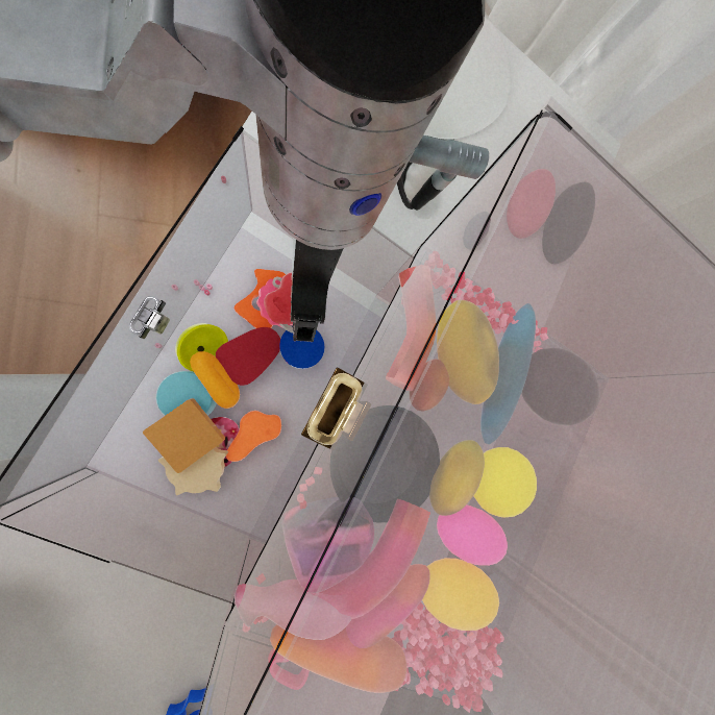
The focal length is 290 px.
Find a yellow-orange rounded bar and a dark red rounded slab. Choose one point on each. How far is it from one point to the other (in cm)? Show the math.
Yellow-orange rounded bar: at (216, 376), depth ≈ 28.7 cm
Dark red rounded slab: at (238, 362), depth ≈ 30.3 cm
Difference across the image ≈ 2.2 cm
Depth difference = 30.3 - 28.7 = 1.6 cm
Straight-line distance = sqrt(difference across the image^2 + depth difference^2) = sqrt(2.2^2 + 1.6^2) = 2.7 cm
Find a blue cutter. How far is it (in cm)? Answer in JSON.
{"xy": [197, 695], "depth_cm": 30.6}
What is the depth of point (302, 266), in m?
0.173
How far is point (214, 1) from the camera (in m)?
0.067
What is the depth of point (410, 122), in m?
0.076
